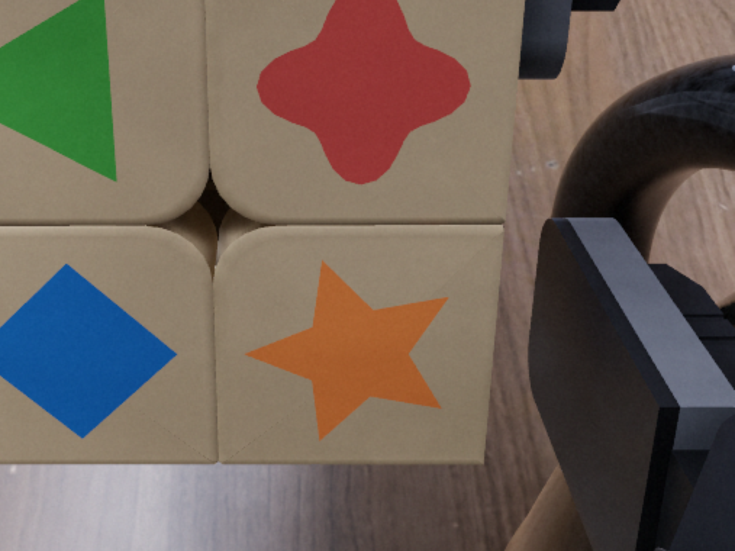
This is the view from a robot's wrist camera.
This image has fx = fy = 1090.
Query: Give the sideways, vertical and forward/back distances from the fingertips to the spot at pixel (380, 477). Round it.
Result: Right: 2 inches, down: 7 inches, forward: 8 inches.
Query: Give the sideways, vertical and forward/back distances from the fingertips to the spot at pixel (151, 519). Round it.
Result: Left: 1 inch, down: 8 inches, forward: 7 inches.
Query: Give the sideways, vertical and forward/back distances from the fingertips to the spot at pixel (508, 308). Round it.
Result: Right: 4 inches, down: 6 inches, forward: 10 inches.
